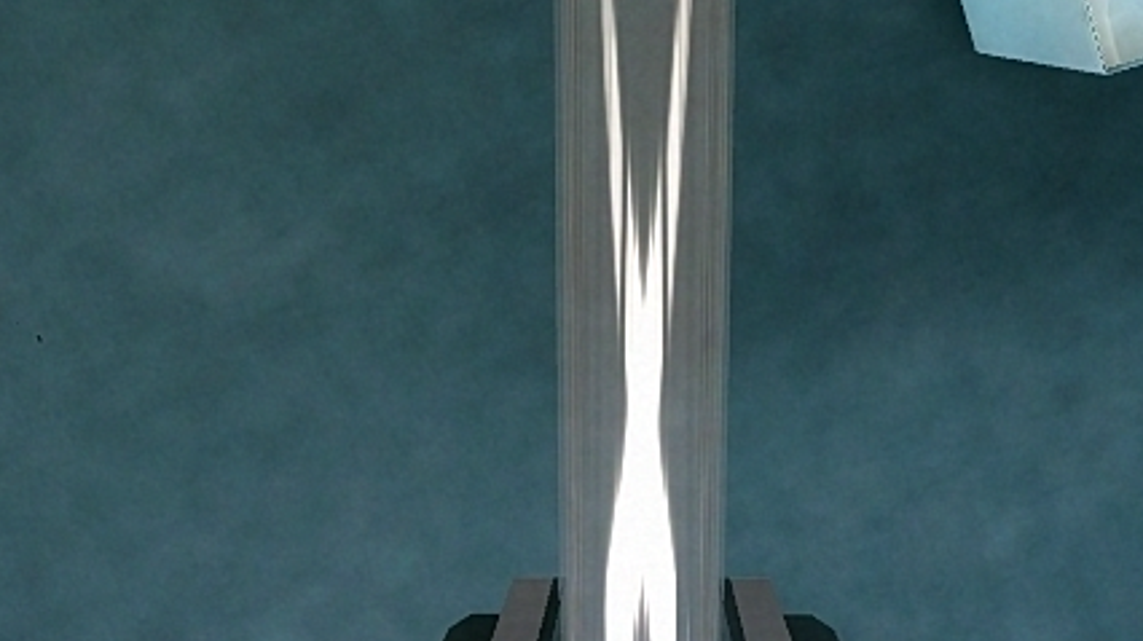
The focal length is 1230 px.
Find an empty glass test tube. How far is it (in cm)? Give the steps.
Position in the image: (634, 518)
Edges: (558, 350), (729, 350)
Size in the image = 729 - 558 = 171 px
Real size ≈ 1.9 cm
Depth = focal length · real size / size in the image = 1230 · 1.9 / 171 = 13.7 cm
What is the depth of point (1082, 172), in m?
0.241
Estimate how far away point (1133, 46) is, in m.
0.166
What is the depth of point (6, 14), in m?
0.233
